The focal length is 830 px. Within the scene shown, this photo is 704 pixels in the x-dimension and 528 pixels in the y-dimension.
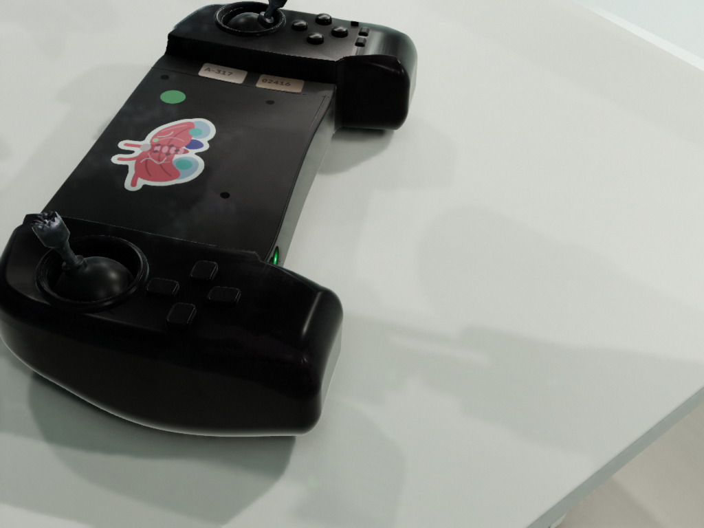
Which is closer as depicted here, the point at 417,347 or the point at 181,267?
the point at 181,267

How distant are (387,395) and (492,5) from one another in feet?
1.025

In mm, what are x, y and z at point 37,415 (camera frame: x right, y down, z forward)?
(-98, 47, 258)

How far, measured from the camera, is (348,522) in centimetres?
24.3

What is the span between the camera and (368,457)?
0.260 m

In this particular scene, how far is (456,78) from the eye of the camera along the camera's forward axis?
437 mm

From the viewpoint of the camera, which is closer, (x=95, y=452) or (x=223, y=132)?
(x=95, y=452)

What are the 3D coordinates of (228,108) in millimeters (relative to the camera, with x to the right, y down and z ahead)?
(-51, -64, 342)

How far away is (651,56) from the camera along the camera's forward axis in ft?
1.574

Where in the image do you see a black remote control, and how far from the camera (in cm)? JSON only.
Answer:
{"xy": [229, 103], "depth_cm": 34.5}

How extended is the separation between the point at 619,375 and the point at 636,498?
2.831 feet

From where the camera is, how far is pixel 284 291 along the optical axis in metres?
0.248

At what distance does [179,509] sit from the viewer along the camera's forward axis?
240 mm

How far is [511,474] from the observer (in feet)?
0.857

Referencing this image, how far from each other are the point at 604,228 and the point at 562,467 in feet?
0.424

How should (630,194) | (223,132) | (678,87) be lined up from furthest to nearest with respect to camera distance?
1. (678,87)
2. (630,194)
3. (223,132)

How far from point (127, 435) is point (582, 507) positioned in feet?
2.996

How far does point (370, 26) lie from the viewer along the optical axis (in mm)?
378
